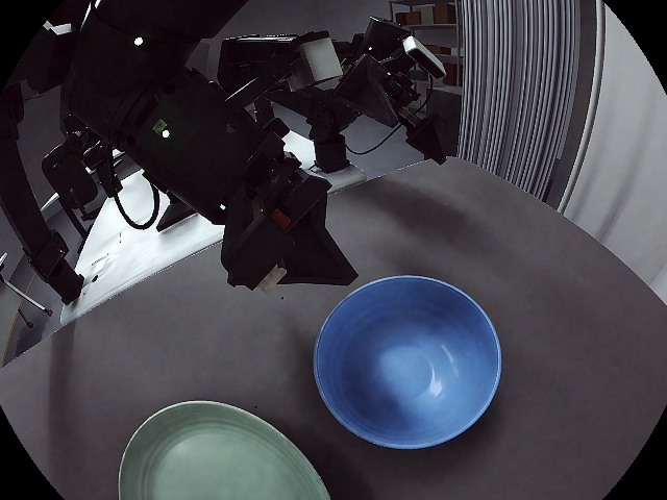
The camera is separated from the blue bowl at <381, 365> by 7.9 in.
As far as I can tell, the spot at pixel <411, 177> is 17.1 in from the camera.
From where the picture was taken, the spot at pixel <334, 341> is about 7.6 in away.
The actual distance between the spot at pixel <349, 76> and the blue bowl at <381, 365> is close to 11.1 in.
Measured point to point, the spot at pixel <443, 382> and the spot at pixel <411, 177> are 14.1 in apart.
Along the camera's viewing axis, the spot at pixel <297, 251> is 5.3 in out.
Measured from the camera, the farther of the spot at pixel <443, 382> and the spot at pixel <349, 76> is the spot at pixel <349, 76>.
